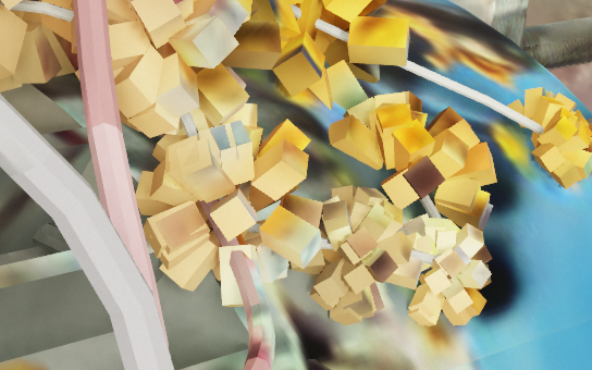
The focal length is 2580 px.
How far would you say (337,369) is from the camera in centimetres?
36.3

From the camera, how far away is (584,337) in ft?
1.37

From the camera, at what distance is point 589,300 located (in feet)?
1.39

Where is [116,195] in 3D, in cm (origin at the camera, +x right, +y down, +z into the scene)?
(-2.2, 0.1, 31.2)

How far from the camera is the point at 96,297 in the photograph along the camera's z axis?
34.9cm

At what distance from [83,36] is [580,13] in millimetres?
498

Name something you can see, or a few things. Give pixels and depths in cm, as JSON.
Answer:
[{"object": "pale grey cable", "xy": [68, 199], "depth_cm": 27.1}, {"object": "pink wire", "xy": [115, 174], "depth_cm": 31.4}]

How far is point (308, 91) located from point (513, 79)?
59 millimetres

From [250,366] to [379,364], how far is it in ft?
0.18

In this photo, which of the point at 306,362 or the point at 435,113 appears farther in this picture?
the point at 435,113

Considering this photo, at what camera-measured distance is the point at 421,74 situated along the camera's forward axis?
42.6cm

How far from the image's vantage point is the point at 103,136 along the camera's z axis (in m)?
0.32

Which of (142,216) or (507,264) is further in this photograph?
(507,264)

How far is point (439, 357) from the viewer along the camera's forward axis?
1.256 ft

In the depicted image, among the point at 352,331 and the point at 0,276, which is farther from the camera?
the point at 352,331

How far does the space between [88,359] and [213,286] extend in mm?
20

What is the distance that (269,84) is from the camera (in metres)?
0.41

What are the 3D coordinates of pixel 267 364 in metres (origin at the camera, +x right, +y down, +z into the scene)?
(-0.004, 0.022, 0.323)
